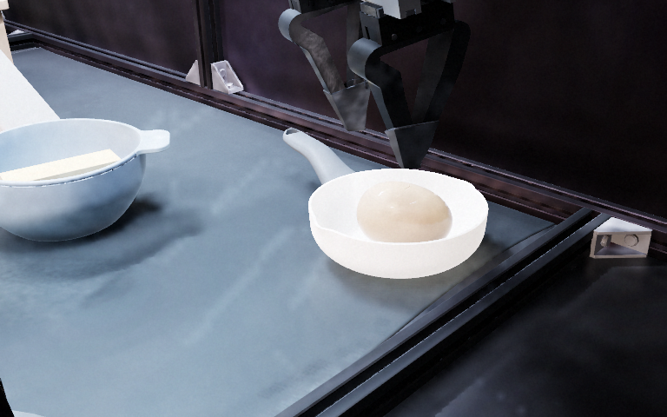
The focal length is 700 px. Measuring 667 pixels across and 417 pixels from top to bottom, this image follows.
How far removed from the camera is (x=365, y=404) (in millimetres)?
301

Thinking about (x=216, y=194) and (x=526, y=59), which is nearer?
(x=526, y=59)

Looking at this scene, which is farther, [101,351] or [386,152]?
[386,152]

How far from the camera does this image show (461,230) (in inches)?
17.99

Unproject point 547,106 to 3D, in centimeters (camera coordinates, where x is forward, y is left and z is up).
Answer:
(48.4, -14.9, 7.1)

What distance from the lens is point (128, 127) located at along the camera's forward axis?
0.52 meters

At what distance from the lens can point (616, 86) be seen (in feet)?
1.46

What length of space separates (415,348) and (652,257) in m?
0.20

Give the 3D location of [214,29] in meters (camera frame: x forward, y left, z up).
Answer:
(0.708, 0.120, 0.182)

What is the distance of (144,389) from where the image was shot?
33.4cm

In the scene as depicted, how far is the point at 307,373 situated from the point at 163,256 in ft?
0.50

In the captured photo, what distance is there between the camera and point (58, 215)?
1.448 feet

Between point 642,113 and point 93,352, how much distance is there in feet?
1.16

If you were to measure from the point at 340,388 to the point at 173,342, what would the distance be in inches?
4.13

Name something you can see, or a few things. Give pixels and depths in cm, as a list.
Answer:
- white frying pan (333,208): 47.3 cm

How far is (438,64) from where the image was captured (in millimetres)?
330

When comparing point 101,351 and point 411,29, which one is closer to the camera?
point 411,29

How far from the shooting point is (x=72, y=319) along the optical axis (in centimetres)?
38.8
